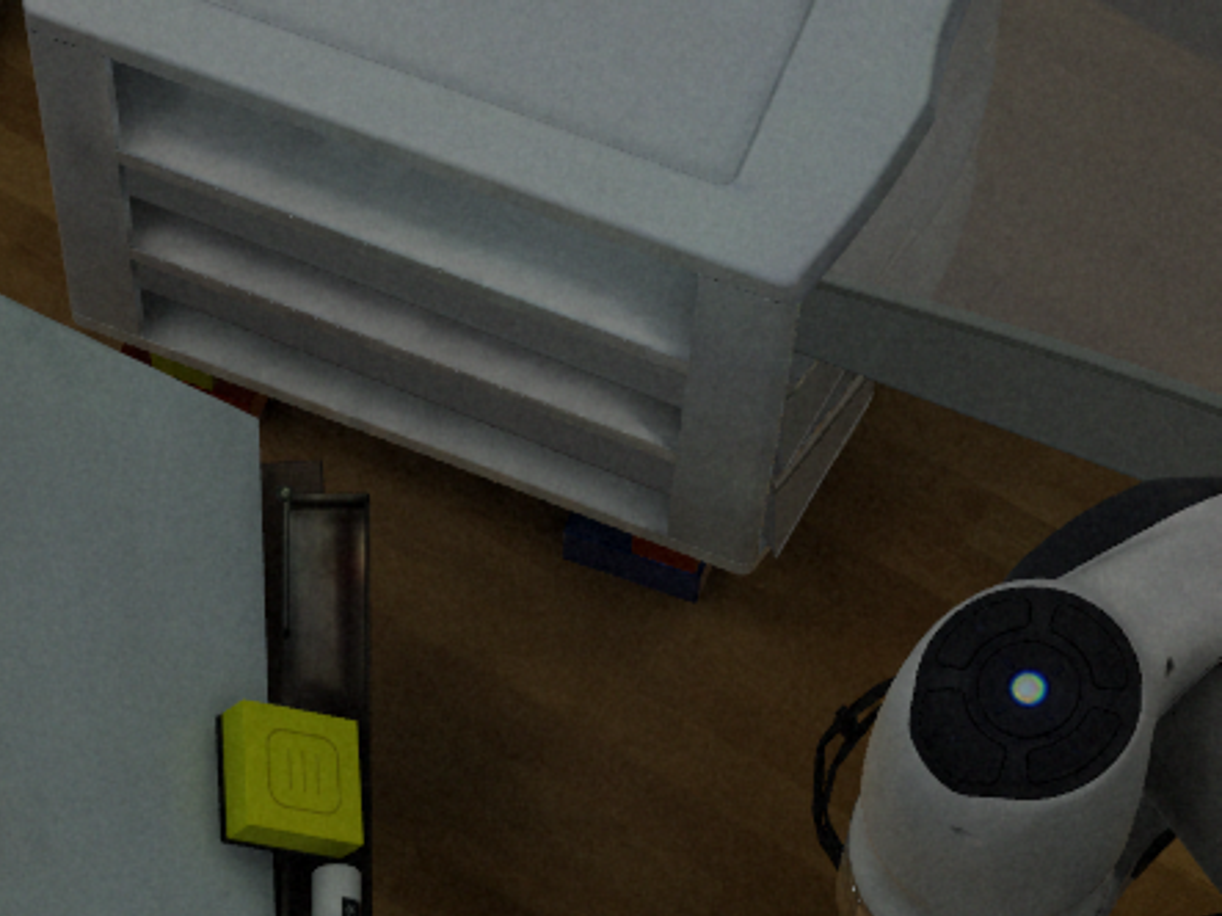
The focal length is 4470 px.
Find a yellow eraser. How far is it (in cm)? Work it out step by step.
Location: (302, 760)
Edge pixels: (286, 706), (292, 854)
Size in pixels = √((292 − 286)² + (854 − 706)²) = 148 px
Real size ≈ 5.4 cm
Depth = focal length × real size / size in pixels = 4470 × 5.4 / 148 = 163.1 cm
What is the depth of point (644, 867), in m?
1.858
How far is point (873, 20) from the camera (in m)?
1.643
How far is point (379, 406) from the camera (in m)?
1.859
